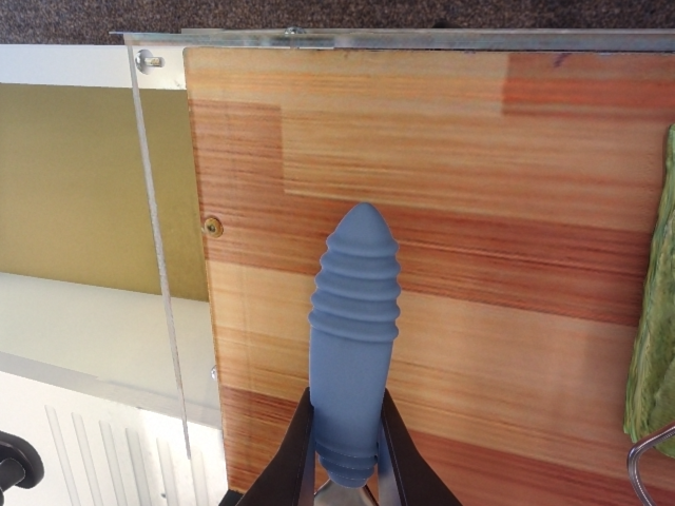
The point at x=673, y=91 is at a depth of 126 mm.
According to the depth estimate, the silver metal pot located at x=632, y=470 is 126 mm from the camera.
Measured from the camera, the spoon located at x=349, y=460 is 135 mm away.
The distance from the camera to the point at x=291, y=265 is 182 mm.
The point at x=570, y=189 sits 142 mm from the camera.
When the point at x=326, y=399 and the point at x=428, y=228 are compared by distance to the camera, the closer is the point at x=326, y=399.
